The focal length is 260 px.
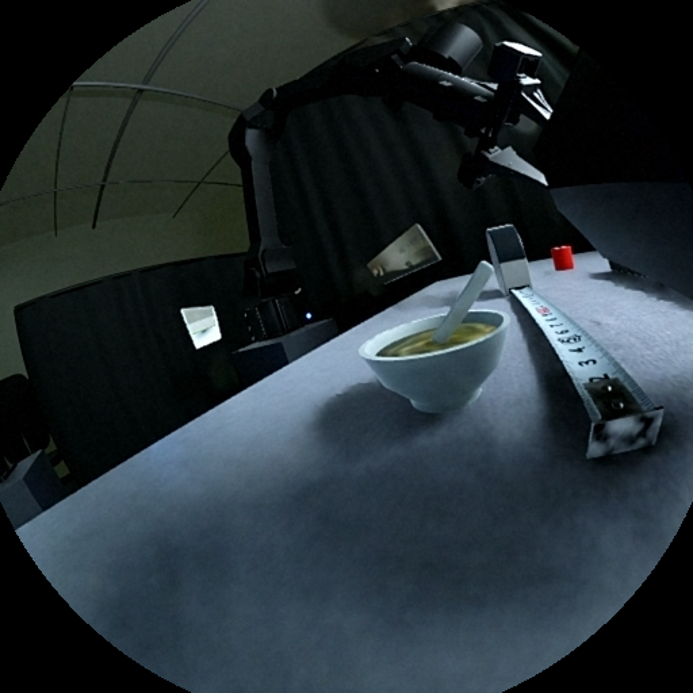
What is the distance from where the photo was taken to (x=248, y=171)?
34.5cm

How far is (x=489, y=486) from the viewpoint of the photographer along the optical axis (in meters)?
0.04

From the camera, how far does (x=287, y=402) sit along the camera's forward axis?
0.11 m

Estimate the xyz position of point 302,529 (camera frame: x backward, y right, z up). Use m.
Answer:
(-0.039, -0.008, -0.033)

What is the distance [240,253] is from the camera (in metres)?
0.94

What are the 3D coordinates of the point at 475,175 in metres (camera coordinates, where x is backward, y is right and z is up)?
(-0.221, 0.143, 0.189)

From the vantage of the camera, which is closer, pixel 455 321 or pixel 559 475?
pixel 559 475

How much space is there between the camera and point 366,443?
0.06 metres

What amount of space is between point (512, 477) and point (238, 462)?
0.07 metres

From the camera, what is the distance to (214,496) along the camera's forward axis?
53 millimetres

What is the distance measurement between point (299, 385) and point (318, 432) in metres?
0.06

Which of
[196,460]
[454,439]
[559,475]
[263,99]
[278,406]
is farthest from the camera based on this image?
[263,99]

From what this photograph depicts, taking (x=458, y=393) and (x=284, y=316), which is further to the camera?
(x=284, y=316)

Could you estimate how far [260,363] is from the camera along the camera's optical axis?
401mm

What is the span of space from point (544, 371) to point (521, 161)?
275 mm

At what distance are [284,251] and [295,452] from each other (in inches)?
15.40

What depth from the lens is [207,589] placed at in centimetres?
2.6
